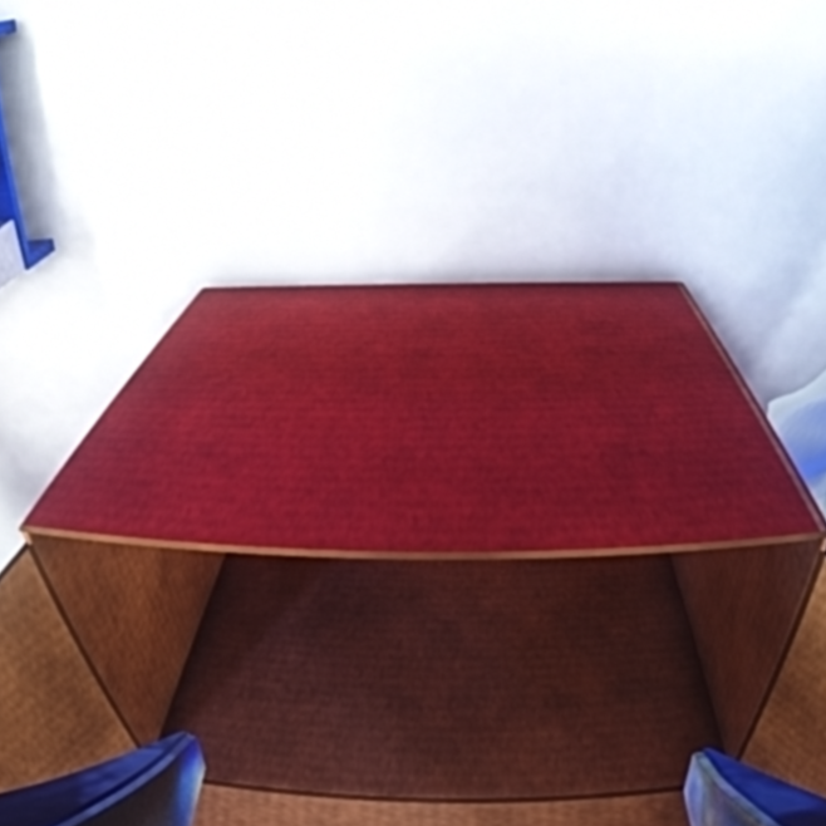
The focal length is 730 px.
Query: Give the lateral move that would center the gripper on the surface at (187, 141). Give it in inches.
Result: I'd say 4.6 in to the left.
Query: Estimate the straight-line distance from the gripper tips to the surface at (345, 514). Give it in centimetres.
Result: roughly 8.3 cm
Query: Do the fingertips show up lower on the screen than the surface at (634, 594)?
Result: Yes.
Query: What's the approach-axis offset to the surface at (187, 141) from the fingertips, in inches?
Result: Around 7.6 in forward.
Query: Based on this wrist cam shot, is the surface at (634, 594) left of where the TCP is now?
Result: no
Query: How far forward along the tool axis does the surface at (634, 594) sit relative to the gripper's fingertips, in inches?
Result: Close to 7.7 in.
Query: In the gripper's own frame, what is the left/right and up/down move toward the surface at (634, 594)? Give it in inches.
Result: Move the gripper 2.9 in to the right and 2.5 in down.
